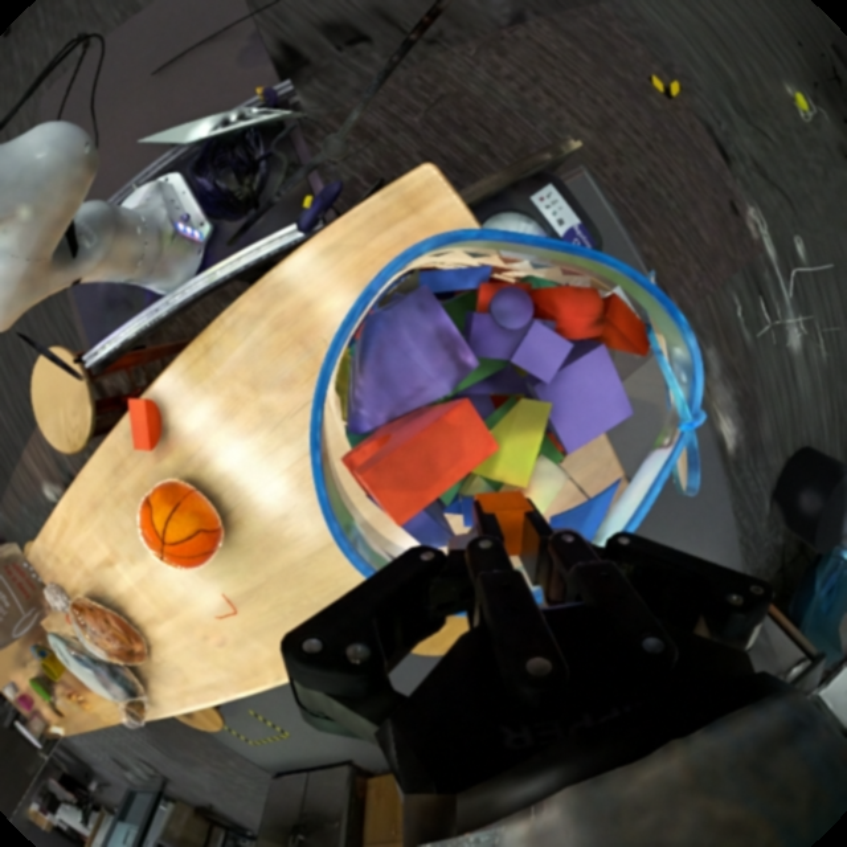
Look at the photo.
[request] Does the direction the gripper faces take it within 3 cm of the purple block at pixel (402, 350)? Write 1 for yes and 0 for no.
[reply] 0
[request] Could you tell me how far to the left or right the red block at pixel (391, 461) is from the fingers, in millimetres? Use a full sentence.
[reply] Taken left-right from the claw, the red block at pixel (391, 461) is located 49 mm left.
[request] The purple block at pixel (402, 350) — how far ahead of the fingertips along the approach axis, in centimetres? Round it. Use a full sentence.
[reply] Looking down the gripper's axis, the fingertips are behind the purple block at pixel (402, 350) by 12 cm.
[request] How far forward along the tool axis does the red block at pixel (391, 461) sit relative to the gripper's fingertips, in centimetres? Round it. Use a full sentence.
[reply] In the pointing direction, the distance still to close between the jaws and the red block at pixel (391, 461) is 5 cm.
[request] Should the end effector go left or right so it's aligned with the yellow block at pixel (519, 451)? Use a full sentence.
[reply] Measured against the claw, the yellow block at pixel (519, 451) lies right.
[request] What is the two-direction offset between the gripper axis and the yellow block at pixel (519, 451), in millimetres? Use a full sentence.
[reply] To center the yellow block at pixel (519, 451) on the tool axis, the gripper moves 44 mm right and 11 mm down.
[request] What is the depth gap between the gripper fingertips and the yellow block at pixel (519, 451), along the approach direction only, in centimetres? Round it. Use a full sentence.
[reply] The approach-axis offset between the TCP and the yellow block at pixel (519, 451) is 14 cm.
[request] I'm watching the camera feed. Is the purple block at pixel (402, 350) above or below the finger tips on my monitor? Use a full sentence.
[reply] In the image, the purple block at pixel (402, 350) is above the finger tips.
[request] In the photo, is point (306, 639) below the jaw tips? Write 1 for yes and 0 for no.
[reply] 1.
